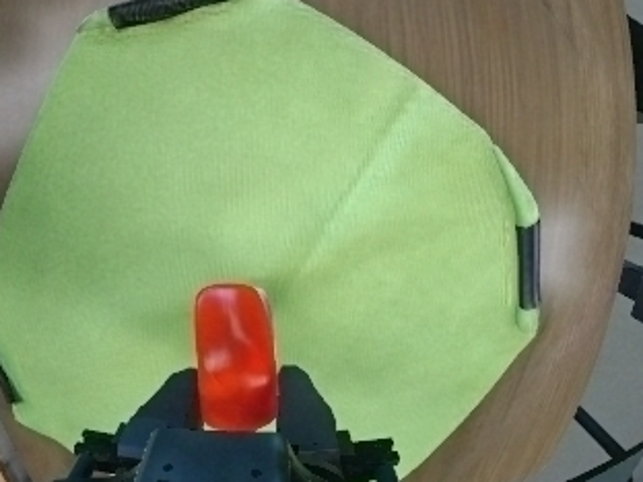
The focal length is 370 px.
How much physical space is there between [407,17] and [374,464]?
0.172 meters

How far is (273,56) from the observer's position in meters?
0.137

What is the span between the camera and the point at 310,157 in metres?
0.151

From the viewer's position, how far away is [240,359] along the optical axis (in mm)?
114

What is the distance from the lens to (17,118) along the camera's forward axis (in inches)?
4.94

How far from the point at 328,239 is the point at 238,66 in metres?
0.082

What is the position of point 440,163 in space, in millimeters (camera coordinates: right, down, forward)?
(54, -34, 159)

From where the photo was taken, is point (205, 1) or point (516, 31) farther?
point (516, 31)

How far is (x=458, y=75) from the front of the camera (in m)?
0.152

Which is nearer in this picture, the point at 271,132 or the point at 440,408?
the point at 271,132

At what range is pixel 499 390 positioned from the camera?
20.7 centimetres

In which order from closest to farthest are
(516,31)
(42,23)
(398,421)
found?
(42,23)
(516,31)
(398,421)

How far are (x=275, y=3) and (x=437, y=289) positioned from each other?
0.150m

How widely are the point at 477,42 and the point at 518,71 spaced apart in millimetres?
27

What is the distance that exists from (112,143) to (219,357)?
101 millimetres

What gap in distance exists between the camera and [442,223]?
16.8 centimetres

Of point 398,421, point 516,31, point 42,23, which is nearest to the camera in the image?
point 42,23

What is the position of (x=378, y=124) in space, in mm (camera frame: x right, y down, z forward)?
(25, -49, 151)

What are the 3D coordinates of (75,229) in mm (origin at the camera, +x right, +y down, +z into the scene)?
(-112, -3, 143)

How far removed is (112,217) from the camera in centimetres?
14.4

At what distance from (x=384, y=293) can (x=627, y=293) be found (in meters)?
0.291

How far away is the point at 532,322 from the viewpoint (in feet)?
0.623

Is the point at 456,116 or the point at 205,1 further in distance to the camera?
the point at 456,116
